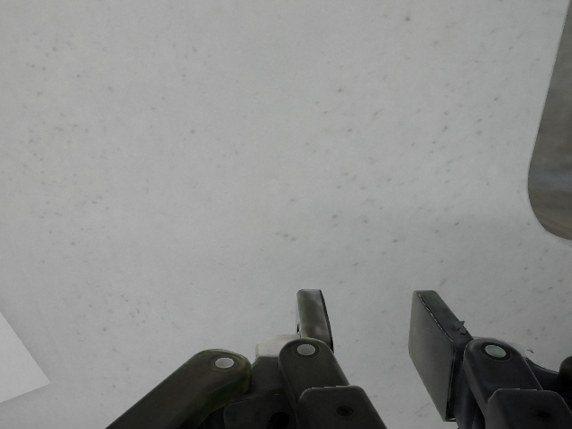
Seen from the camera, pixel (73, 164) lies at a depth of 10.6 inches.
From the viewpoint of this photo, pixel (156, 18) is 9.7 inches away.
Between pixel (404, 180) and pixel (566, 382), the object deeper in the scene is pixel (404, 180).
The distance from the camera to pixel (23, 114) comes out to 10.2 inches.
The Euclidean distance from pixel (404, 180) to pixel (375, 30) measures 2.9 inches.
Along the camera's viewing axis, pixel (383, 310) is 12.1 inches out.
Relative to the camera, pixel (375, 30) sits at a depth of 10.0 inches.
